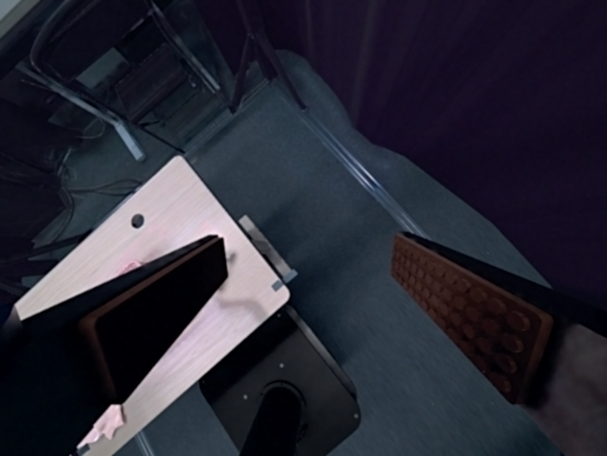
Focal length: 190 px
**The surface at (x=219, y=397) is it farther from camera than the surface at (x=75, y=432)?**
Yes.

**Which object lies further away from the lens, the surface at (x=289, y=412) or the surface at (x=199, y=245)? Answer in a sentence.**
Comparing the surface at (x=289, y=412) with the surface at (x=199, y=245), the object at greater depth is the surface at (x=289, y=412).

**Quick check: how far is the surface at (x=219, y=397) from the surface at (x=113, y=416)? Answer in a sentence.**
A string stretched from the surface at (x=219, y=397) to the surface at (x=113, y=416) would measure 32.7 cm.

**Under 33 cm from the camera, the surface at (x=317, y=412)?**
No.

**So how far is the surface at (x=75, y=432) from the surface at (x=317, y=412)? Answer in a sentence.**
As the crow flies, the surface at (x=75, y=432) to the surface at (x=317, y=412) is 94.4 cm.

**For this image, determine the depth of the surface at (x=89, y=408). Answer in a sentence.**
From the lens, the surface at (x=89, y=408) is about 3.4 cm away.

